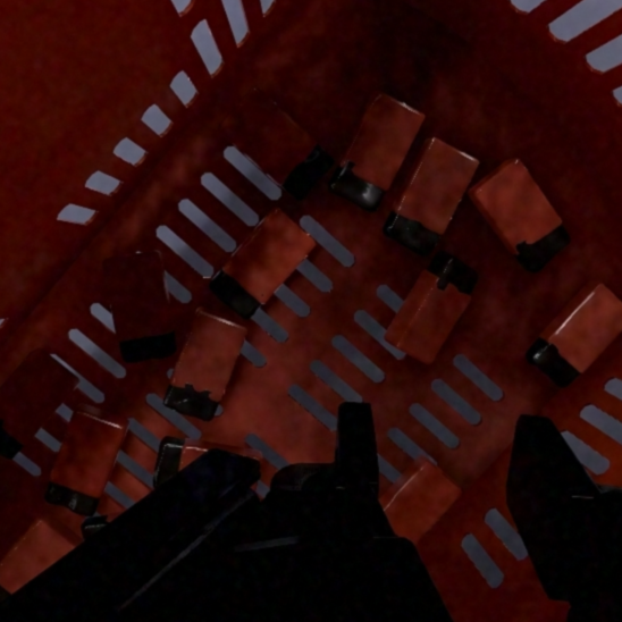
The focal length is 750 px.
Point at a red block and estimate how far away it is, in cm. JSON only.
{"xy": [384, 154], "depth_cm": 29.4}
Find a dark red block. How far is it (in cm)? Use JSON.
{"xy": [293, 153], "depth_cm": 29.2}
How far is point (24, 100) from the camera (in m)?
0.179
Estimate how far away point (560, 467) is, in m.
0.138
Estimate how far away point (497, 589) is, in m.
0.278
